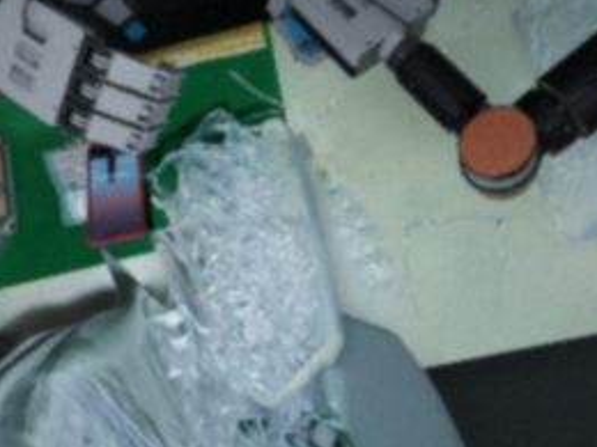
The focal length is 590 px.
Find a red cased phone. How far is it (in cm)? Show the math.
Position in the image: (125, 205)
Edge pixels: (87, 195), (144, 195)
Apparent size = 144 - 87 = 57 px
Real size ≈ 8.0 cm
Distance from the camera = focal length · real size / apparent size = 590 · 8.0 / 57 = 82.8 cm
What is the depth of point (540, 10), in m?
0.783
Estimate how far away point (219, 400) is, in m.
0.905
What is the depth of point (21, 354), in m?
0.816
